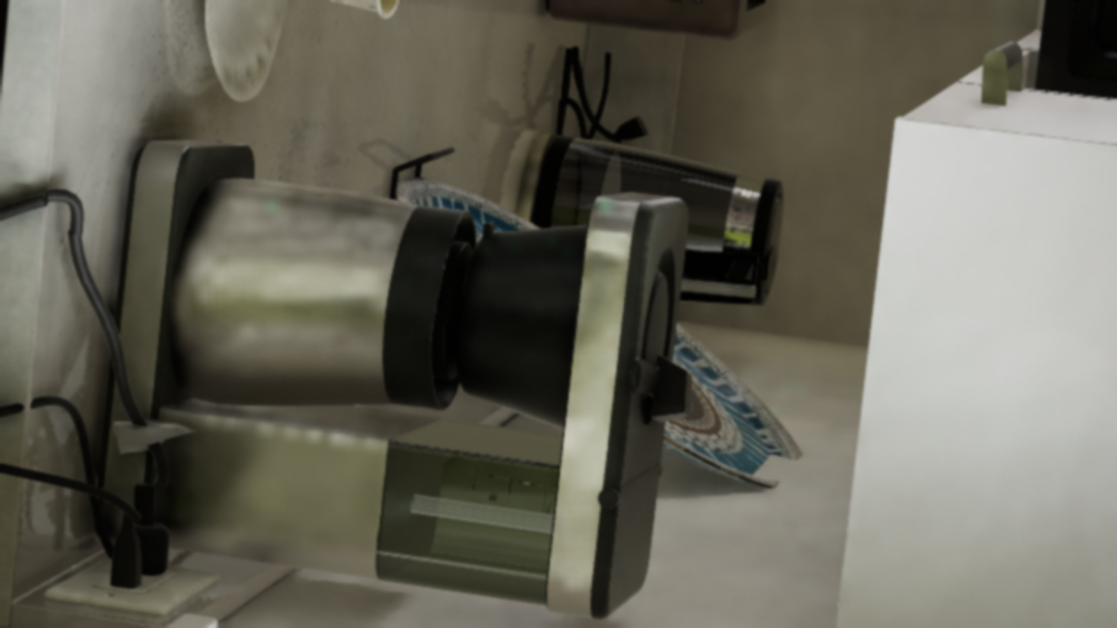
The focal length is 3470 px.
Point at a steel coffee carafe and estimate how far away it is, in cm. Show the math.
Pixel: (339, 321)
Edges: (173, 283), (434, 315)
Size in the image = √((434 - 173)² + (315 - 283)²) = 263 px
True size ≈ 17.0 cm
Depth = focal length · true size / size in the image = 3470 · 17.0 / 263 = 224.3 cm
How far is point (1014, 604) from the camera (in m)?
2.016
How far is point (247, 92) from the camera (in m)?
2.417
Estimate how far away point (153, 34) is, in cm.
224.3
